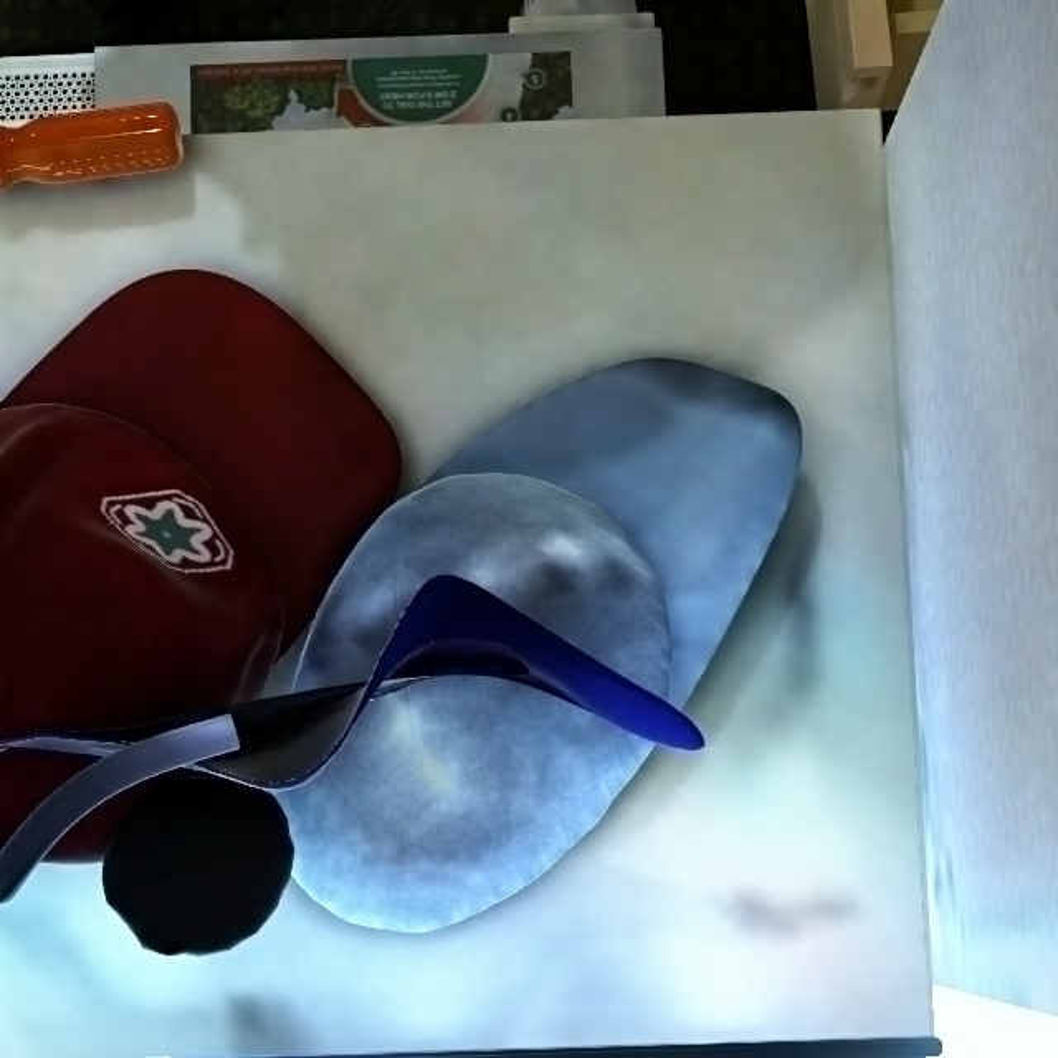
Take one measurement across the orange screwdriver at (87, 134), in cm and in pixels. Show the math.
Actual size: about 2.9 cm
Edge pixels: (84, 111), (93, 178)
Apparent size = sqrt((93 - 84)^2 + (178 - 111)^2) = 68 px
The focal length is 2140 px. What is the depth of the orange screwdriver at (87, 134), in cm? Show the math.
Distance from the camera = focal length * actual size / apparent size = 2140 * 2.9 / 68 = 91.3 cm
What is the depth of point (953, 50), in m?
0.784
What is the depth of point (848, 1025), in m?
0.891
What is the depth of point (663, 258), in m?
0.946
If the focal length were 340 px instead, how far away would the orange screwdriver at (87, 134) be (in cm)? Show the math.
Distance from the camera = focal length * actual size / apparent size = 340 * 2.9 / 68 = 14.5 cm
